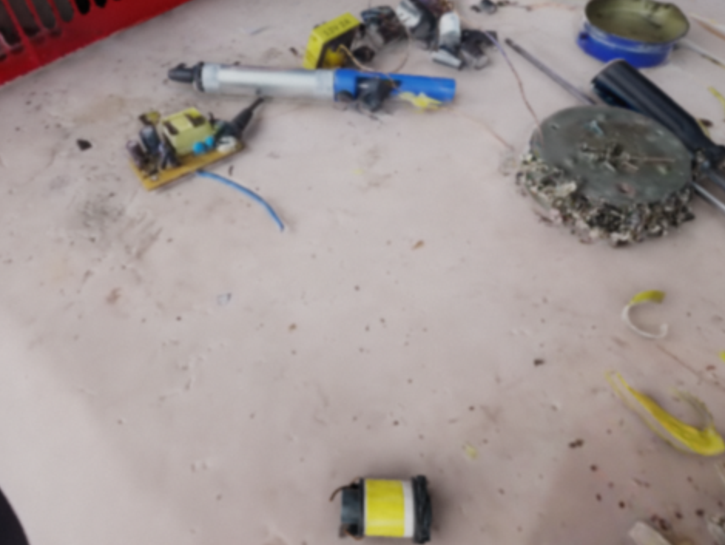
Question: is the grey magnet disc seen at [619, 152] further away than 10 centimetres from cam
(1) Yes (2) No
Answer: 1

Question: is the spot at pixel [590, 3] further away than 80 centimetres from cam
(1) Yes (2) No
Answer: 2

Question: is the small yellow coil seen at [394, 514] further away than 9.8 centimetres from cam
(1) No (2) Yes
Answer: 2

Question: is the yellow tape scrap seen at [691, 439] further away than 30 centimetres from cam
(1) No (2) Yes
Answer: 1

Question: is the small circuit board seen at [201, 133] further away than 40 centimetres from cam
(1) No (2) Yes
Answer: 1

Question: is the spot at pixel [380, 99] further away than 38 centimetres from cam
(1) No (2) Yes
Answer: 1

